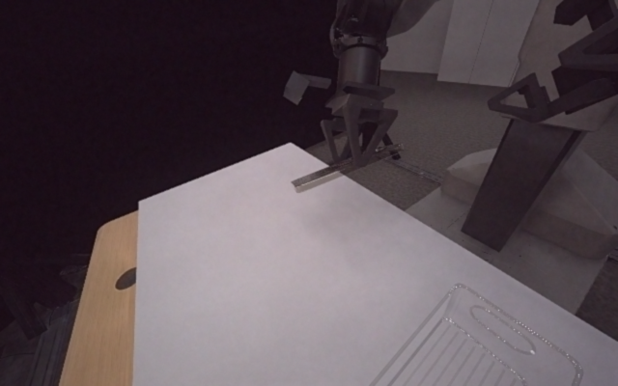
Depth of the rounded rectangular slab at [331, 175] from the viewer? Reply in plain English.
That's 0.282m.
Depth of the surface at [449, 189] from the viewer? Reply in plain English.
The depth is 0.901m.
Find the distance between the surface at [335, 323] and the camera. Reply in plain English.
The camera is 0.290m from the surface at [335, 323].
